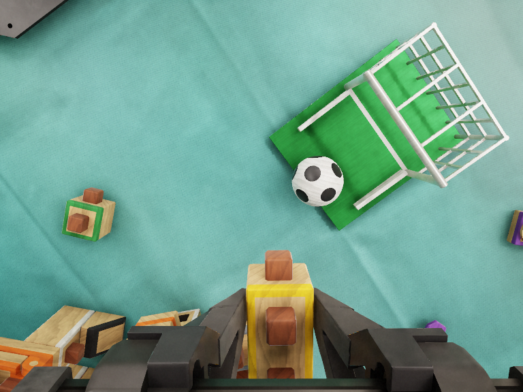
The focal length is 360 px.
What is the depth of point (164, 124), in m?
0.337
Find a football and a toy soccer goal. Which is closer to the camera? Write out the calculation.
Football: at (325, 184), depth ≈ 29.3 cm
Toy soccer goal: at (408, 124), depth ≈ 32.9 cm
Depths: 29.3 < 32.9
Answer: football
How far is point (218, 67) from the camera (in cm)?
32.7
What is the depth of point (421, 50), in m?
0.322
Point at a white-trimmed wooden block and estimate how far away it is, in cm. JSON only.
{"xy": [52, 330], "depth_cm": 32.6}
